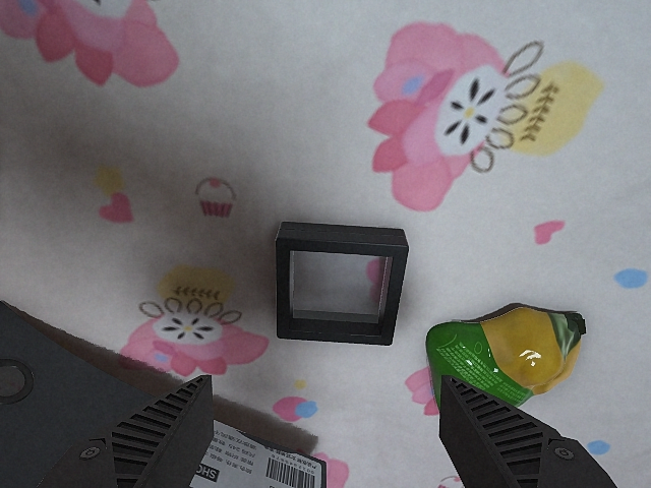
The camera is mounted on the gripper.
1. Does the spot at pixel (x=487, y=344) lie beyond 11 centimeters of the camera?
Yes.
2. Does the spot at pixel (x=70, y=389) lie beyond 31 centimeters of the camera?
No.
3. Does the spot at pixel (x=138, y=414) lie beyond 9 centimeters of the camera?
Yes.
